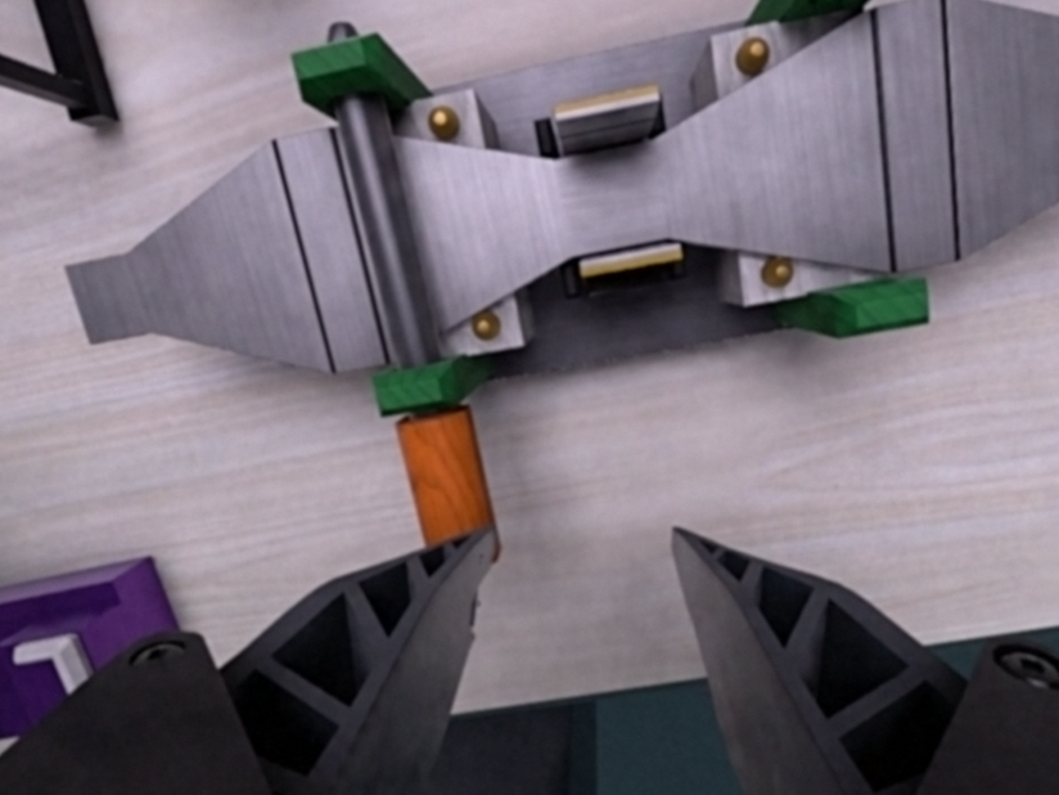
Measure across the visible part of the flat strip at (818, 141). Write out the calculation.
True span ≈ 4.8 cm
Edge pixels: (798, 51), (847, 267)
Span in pixels = √((847 − 798)² + (267 − 51)²) = 221 px
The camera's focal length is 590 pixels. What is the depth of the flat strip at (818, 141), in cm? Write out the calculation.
Depth = focal length × true span ÷ span in pixels = 590 × 4.8 ÷ 221 = 12.8 cm
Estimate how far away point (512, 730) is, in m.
0.348
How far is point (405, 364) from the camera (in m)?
0.134
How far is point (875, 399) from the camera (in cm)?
18.5
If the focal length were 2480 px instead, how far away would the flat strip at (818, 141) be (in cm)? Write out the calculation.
Depth = focal length × true span ÷ span in pixels = 2480 × 4.8 ÷ 221 = 53.9 cm
